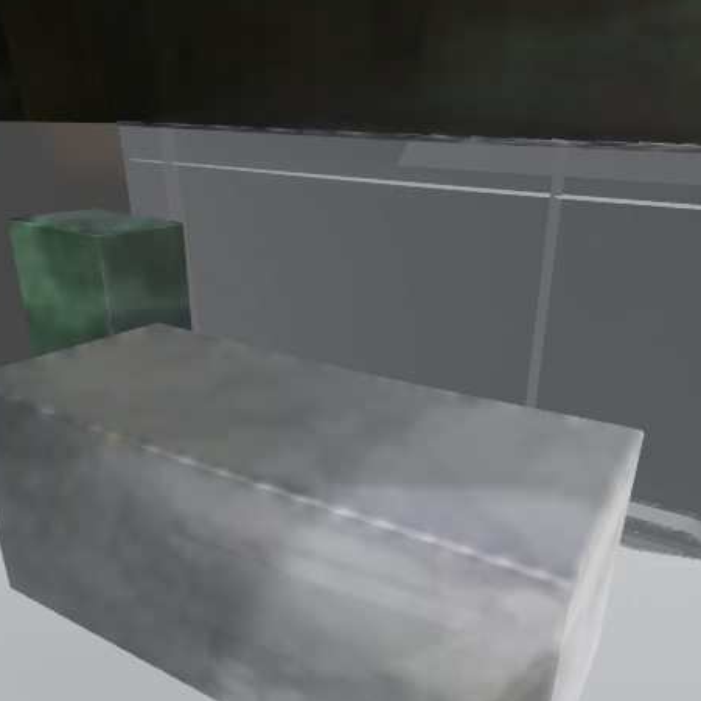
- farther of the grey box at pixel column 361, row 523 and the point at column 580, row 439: the point at column 580, row 439
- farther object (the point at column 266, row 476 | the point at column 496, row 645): the point at column 266, row 476
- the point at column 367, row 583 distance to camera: 0.106m
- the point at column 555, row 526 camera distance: 0.098m
